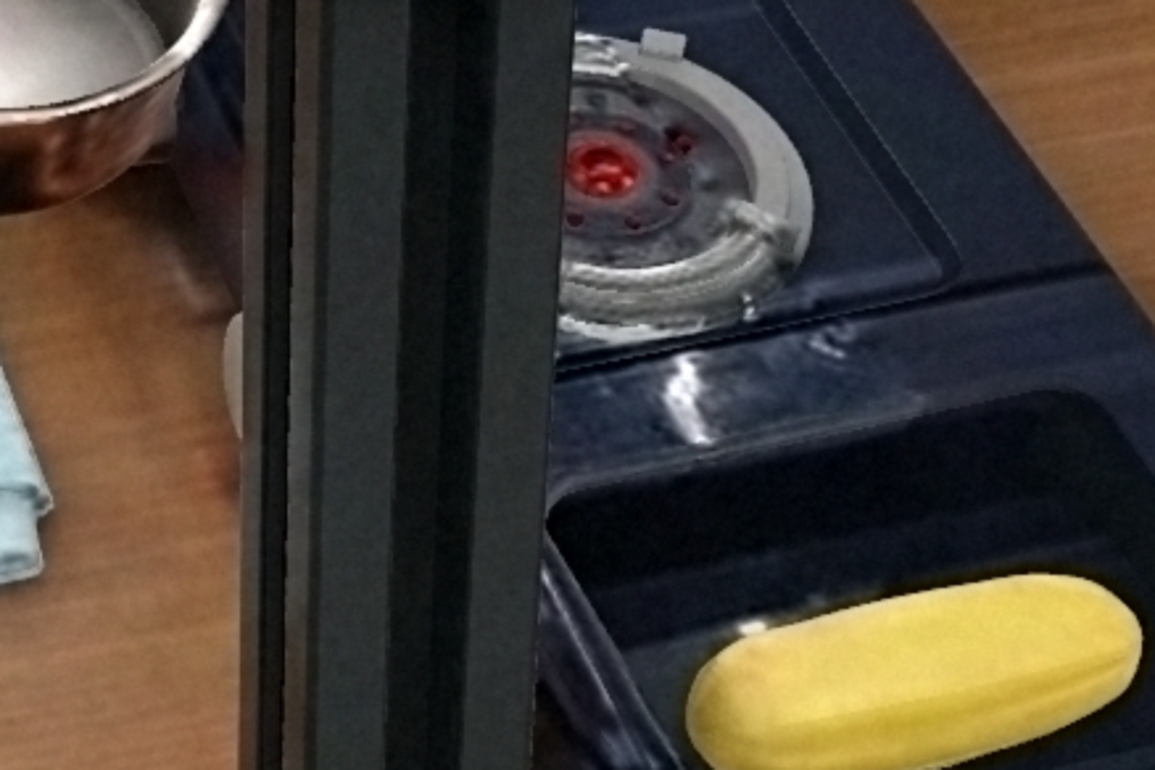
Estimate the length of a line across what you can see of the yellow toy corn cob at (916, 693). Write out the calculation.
True size ≈ 3.1 cm
Edge pixels: (893, 599), (936, 769)
Apparent size = √((936 - 893)² + (769 - 599)²) = 175 px
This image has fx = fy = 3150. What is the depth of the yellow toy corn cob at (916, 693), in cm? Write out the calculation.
Depth = focal length × true size / apparent size = 3150 × 3.1 / 175 = 55.8 cm
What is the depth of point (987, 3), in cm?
75.8
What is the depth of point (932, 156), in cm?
64.8
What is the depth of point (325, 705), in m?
0.254
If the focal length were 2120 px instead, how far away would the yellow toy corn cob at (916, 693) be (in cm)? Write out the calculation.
Depth = focal length × true size / apparent size = 2120 × 3.1 / 175 = 37.6 cm
